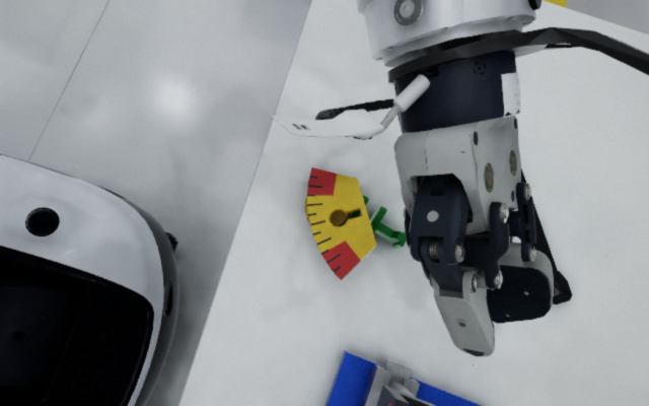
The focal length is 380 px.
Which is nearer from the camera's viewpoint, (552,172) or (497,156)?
(497,156)

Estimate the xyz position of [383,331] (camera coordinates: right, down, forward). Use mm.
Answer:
(51, 110, 326)

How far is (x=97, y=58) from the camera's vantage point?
1.093 m

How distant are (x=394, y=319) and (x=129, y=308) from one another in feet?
2.063

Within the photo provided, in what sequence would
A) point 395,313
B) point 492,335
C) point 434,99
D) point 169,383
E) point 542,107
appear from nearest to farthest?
point 434,99, point 492,335, point 395,313, point 542,107, point 169,383

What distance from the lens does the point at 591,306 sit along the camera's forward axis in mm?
348

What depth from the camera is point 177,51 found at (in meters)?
1.121

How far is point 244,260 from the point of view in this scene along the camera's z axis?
1.067ft

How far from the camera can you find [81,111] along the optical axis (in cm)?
105.7

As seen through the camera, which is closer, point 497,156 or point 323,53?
point 497,156

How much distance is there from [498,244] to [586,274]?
25.5 cm

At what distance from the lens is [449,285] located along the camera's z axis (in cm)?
17.9

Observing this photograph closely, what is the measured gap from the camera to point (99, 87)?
1076 mm

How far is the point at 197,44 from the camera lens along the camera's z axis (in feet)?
3.712

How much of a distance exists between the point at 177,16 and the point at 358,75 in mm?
1005

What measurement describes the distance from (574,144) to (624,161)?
54 millimetres

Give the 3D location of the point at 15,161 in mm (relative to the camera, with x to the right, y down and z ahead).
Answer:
(-567, -75, 700)
